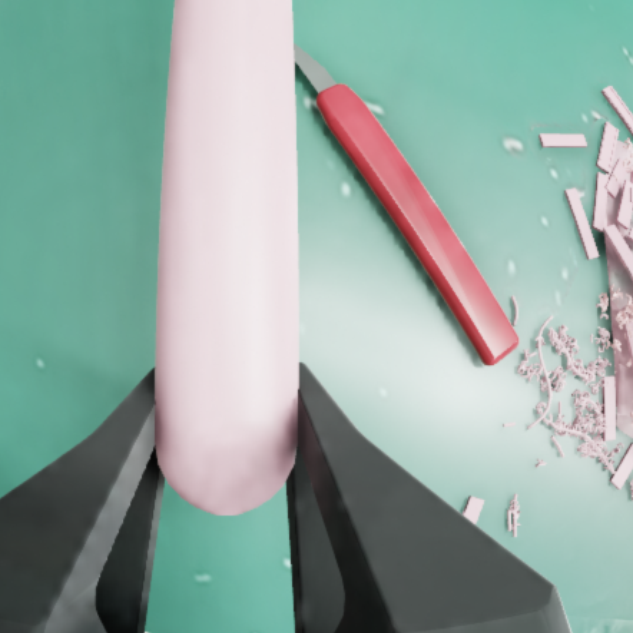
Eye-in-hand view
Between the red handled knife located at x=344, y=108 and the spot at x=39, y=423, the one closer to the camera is the spot at x=39, y=423.
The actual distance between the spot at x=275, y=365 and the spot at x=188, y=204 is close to 3.3 centimetres.
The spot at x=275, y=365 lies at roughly 9.3 centimetres from the camera.
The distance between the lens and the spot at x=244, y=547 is 16.6 centimetres.
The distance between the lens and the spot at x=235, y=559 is 16.5 centimetres.
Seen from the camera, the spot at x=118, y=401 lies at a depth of 16.8 centimetres.
